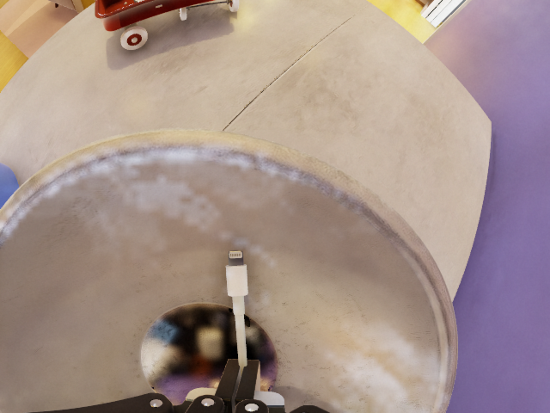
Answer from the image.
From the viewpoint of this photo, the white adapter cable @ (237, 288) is 3.9 inches away.
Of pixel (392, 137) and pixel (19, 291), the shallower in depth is pixel (19, 291).
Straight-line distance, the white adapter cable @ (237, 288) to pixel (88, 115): 5.8 inches.
